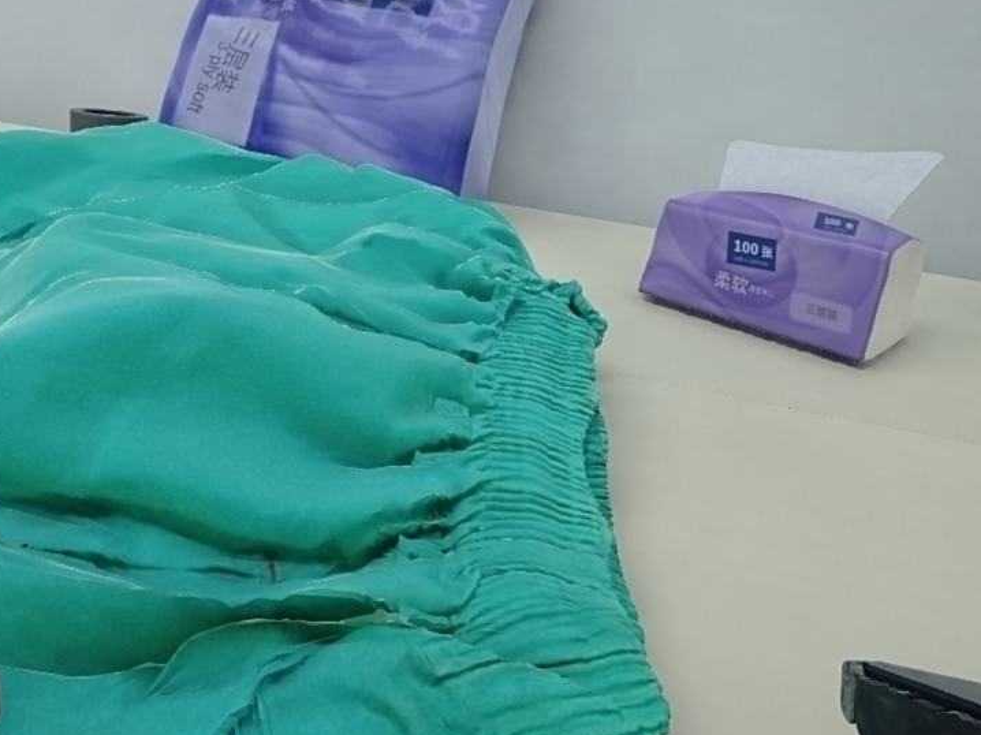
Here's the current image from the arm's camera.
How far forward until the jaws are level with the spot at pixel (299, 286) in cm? Something like 13.2 centimeters.
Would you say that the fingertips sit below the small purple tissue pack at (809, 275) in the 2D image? Yep.
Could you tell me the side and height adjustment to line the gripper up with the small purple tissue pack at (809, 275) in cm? 16.6 centimeters to the right and 2.1 centimeters up.
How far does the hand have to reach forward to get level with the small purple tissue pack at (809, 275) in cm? I'd say 29.6 centimeters.
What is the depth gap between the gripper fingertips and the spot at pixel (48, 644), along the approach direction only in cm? 2.8 centimeters more.
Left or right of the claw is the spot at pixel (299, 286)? left
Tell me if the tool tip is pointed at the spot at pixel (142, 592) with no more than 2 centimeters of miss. nope
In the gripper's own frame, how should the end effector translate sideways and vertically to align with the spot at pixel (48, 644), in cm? It's 5.4 centimeters to the left and 1.2 centimeters down in the gripper's frame.
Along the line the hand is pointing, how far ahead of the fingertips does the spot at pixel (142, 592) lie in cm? Approximately 3.8 centimeters.
